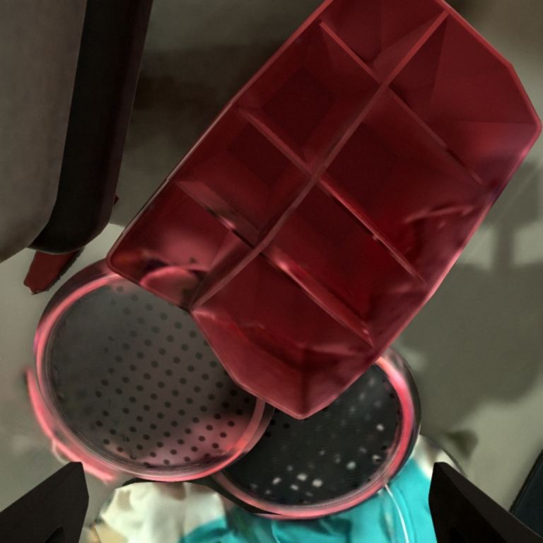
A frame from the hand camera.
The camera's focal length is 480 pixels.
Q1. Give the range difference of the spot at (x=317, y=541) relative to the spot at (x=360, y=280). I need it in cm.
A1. 13.8 cm.

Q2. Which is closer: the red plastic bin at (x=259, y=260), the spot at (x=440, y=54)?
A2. The spot at (x=440, y=54).

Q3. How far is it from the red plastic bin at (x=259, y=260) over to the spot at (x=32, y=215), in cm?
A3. 20.3 cm.

